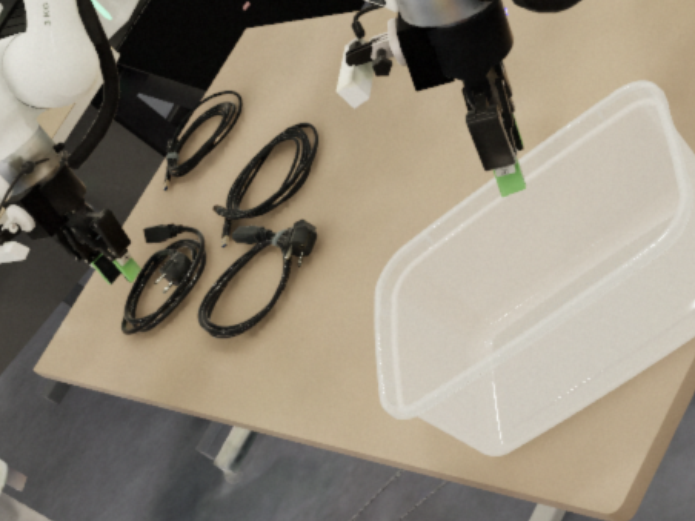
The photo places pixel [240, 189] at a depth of 204 cm.
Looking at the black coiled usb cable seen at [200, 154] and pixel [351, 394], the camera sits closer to pixel [351, 394].
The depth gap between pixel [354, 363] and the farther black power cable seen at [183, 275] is 38 cm.
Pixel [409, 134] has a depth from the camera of 182 cm.
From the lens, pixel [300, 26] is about 224 cm away.
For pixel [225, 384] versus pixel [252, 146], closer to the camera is pixel [225, 384].
